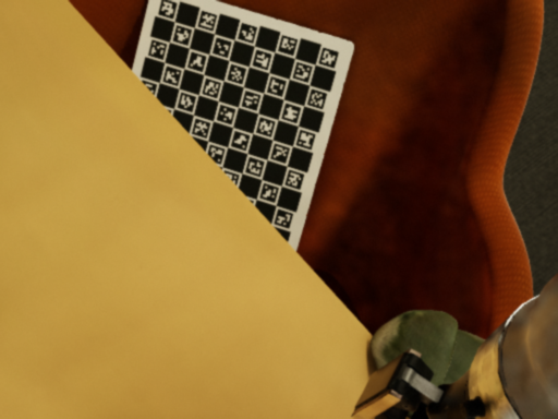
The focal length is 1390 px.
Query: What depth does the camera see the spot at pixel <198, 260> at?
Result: 106.3 centimetres.
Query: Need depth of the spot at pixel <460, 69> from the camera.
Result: 122.6 centimetres.
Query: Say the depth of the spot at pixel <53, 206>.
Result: 107.7 centimetres.
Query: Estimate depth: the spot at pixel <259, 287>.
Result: 105.5 centimetres.
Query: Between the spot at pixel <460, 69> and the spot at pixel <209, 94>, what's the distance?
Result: 24.3 centimetres.
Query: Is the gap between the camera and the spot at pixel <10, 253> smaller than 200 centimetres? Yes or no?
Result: Yes.
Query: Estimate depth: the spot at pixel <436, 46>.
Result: 124.1 centimetres.
